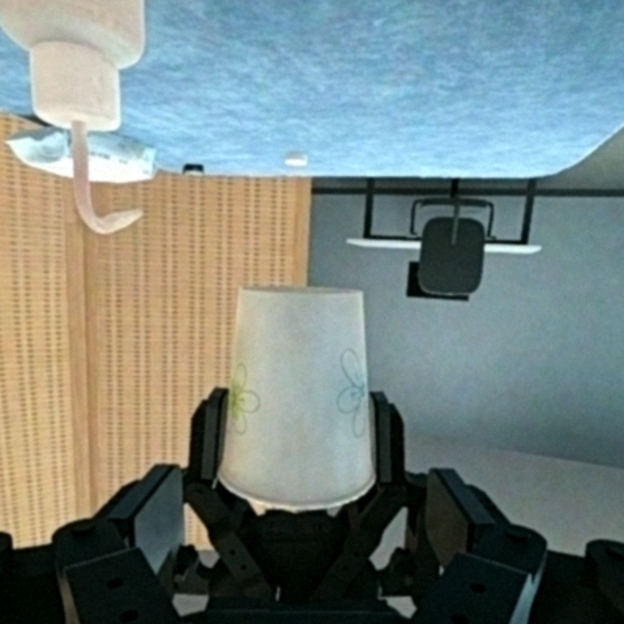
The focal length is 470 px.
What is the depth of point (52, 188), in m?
1.014
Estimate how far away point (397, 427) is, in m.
0.209
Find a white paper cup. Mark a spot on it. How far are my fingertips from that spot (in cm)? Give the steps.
Where the fingertips would meet: pixel (304, 493), depth: about 14.8 cm
White paper cup: pixel (324, 414), depth: about 18.5 cm
Ahead = object depth - fingertip depth = 18.5 - 14.8 = 3.7 cm
Right of the fingertips: about 0.7 cm
Down from the fingertips: about -2.0 cm
Straight-line distance = sqrt(ahead^2 + right^2 + down^2) = sqrt(3.7^2 + 0.7^2 + (-2.0)^2) = 4.3 cm
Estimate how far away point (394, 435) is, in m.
0.211
